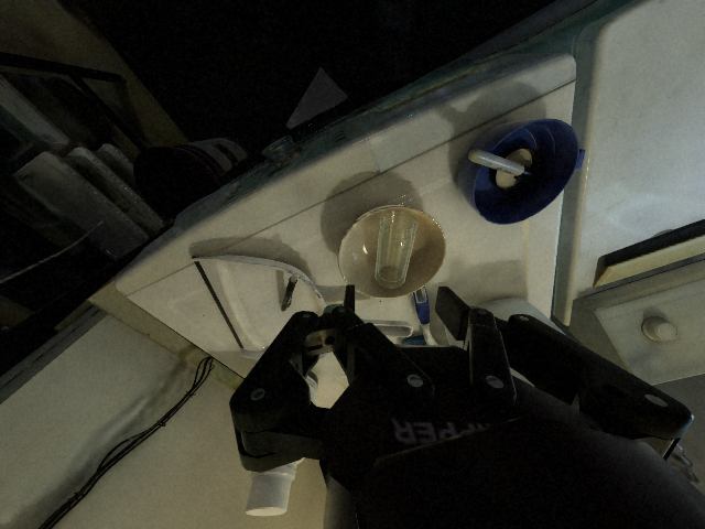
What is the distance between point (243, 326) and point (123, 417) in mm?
269

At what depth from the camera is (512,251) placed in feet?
1.144

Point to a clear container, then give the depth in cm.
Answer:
(391, 259), 27.3 cm

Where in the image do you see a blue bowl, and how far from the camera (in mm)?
[556, 162], 247 mm

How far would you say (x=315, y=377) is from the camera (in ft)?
1.661

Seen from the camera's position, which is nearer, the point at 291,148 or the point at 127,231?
the point at 291,148

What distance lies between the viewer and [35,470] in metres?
0.301

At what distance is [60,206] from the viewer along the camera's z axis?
0.726 meters

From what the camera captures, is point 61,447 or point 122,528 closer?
point 61,447

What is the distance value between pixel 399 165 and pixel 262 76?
1127 millimetres

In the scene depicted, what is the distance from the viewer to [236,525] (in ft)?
1.622

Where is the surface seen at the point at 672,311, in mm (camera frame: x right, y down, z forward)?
(659, 96, 450)

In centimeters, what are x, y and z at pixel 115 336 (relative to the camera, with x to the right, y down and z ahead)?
(-46.3, 14.1, 42.6)

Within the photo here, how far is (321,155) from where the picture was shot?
263 millimetres

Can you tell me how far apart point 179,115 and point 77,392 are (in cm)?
122.7

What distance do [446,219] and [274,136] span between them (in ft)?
3.732

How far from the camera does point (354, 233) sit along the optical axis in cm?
30.1

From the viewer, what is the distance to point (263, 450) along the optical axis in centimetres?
6.8

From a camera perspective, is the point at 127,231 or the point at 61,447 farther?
the point at 127,231
